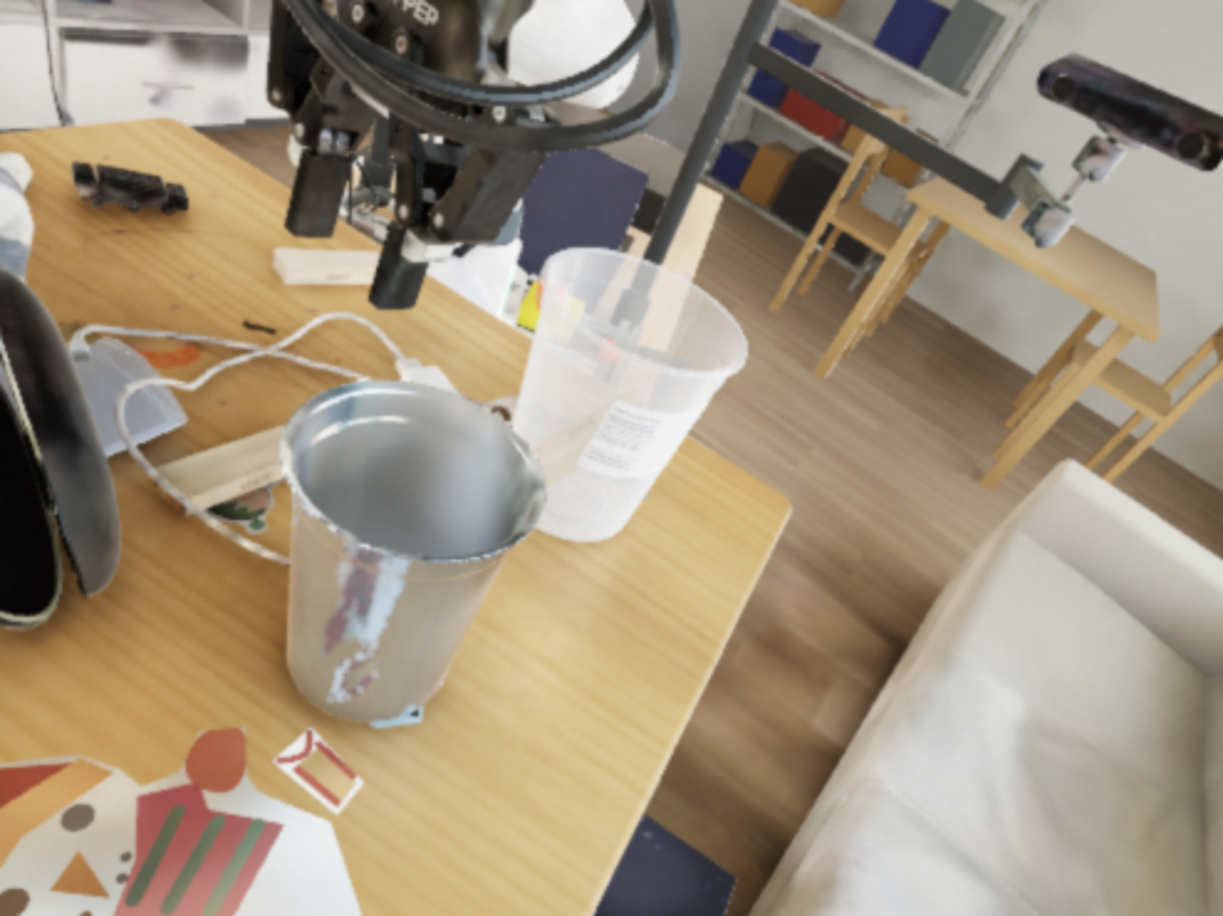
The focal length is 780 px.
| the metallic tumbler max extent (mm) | 136 |
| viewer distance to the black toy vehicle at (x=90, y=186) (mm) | 509 |
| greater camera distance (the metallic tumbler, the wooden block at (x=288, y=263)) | wooden block |
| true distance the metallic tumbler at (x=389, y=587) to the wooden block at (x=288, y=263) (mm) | 363 |
